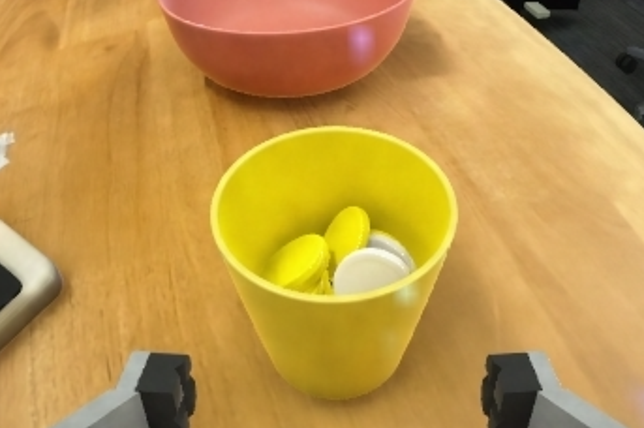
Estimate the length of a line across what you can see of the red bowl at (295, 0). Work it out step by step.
Physical size ≈ 14.6 cm
Edges: (163, 15), (409, 15)
Size in the image = 409 − 163 = 246 px
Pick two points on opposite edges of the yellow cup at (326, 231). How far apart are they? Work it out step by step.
Physical size ≈ 8.9 cm
Edges: (272, 360), (371, 129)
Size in the image = √((371 − 272)² + (360 − 129)²) = 251 px
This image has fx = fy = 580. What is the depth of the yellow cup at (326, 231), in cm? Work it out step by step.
Depth = focal length × physical size / size in the image = 580 × 8.9 / 251 = 20.6 cm
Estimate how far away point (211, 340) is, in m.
0.241
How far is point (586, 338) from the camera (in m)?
0.238
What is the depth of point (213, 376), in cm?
22.9
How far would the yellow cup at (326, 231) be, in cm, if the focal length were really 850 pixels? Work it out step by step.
Depth = focal length × physical size / size in the image = 850 × 8.9 / 251 = 30.1 cm
